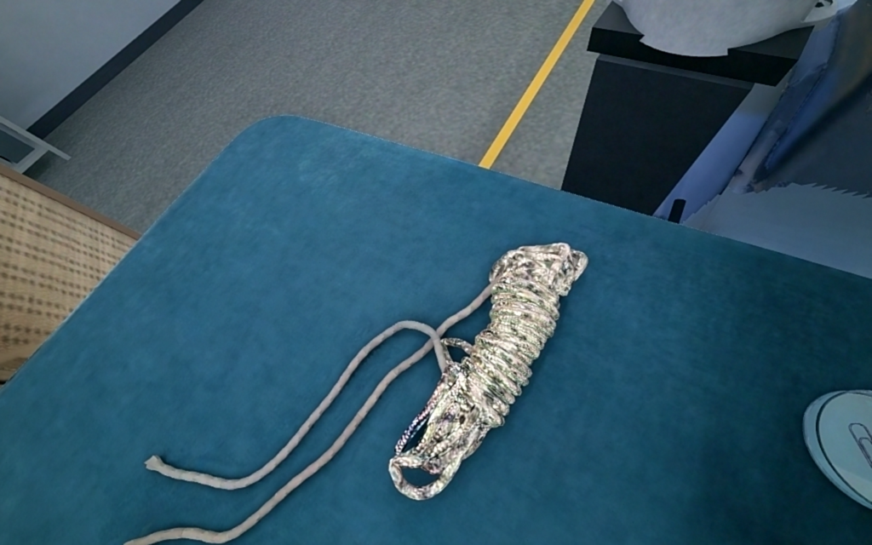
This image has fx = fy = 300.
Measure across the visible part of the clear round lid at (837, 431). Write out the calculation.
True span ≈ 4.9 cm
Edges: (837, 391), (837, 486)
Span in the image = 486 - 391 = 95 px
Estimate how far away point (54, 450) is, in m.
0.261
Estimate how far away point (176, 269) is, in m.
0.319
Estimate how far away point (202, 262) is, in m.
0.316
